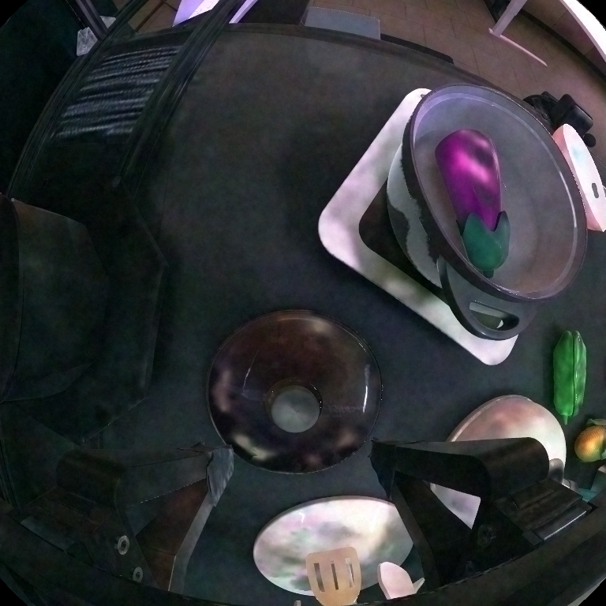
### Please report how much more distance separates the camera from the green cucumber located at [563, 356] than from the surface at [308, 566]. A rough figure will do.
0.04 m

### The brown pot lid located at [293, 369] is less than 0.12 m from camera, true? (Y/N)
N

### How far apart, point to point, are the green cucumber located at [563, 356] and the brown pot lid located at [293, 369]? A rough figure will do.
0.23 m

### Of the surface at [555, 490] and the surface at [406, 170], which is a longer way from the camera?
the surface at [406, 170]

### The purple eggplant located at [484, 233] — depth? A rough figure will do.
0.12 m

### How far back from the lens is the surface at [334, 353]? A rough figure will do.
0.17 m

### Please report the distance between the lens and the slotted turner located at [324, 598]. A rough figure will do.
0.10 m

